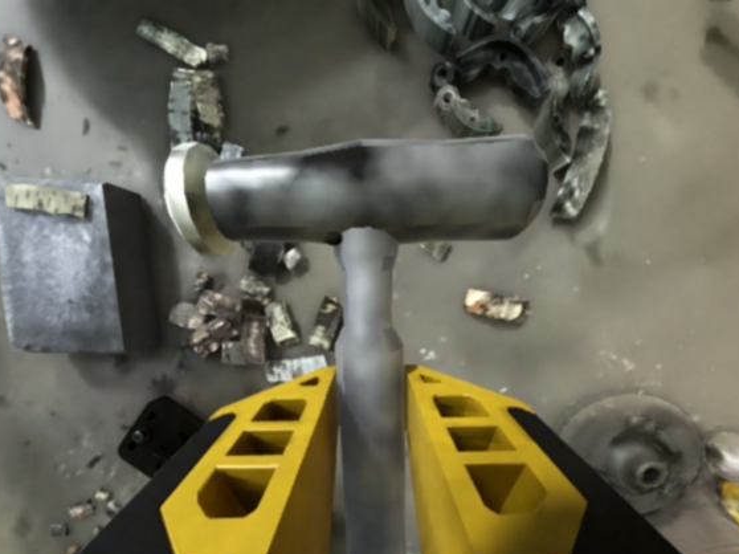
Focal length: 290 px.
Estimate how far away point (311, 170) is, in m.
0.068
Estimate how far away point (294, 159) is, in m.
0.070
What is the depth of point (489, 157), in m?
0.066
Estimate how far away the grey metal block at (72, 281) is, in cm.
21.5
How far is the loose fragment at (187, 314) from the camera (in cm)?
25.7
